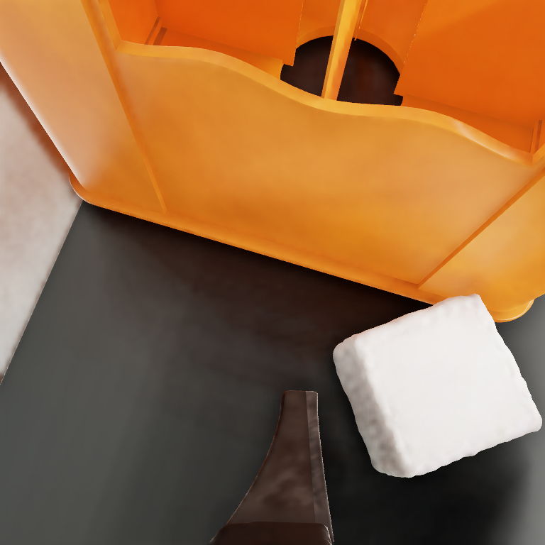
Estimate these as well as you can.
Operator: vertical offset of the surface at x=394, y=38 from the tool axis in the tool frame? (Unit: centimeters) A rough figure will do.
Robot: The TCP, moving up or down in the gripper's own frame to center on the surface at x=394, y=38, needs to go 9 cm up.
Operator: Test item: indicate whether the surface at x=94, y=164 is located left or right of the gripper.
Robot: Hmm, left.
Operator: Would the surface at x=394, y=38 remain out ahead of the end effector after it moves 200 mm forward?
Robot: Nope
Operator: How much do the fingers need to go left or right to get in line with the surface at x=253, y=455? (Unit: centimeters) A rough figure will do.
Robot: Roughly 4 cm to the left for the surface at x=253, y=455.
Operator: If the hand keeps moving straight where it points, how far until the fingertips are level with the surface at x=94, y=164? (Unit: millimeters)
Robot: Around 25 mm to go.
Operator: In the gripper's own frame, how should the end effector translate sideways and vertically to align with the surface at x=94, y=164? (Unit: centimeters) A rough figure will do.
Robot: The in-plane displacement from the gripper axis to the surface at x=94, y=164 amounts to 8 cm to the left and 6 cm up.
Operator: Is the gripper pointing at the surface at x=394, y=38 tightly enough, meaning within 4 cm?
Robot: Nope
